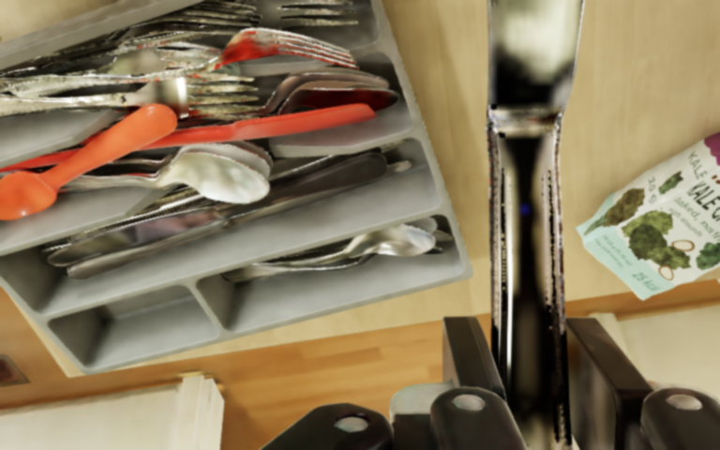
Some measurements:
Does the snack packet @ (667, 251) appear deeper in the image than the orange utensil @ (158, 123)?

Yes

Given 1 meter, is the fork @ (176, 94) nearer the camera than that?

Yes

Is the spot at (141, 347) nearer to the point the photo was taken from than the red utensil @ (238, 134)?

No

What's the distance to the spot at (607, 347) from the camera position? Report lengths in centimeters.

14.9 centimeters

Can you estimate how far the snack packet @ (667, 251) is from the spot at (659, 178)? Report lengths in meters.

0.052 meters

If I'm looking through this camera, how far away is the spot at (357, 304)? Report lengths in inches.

22.3 inches

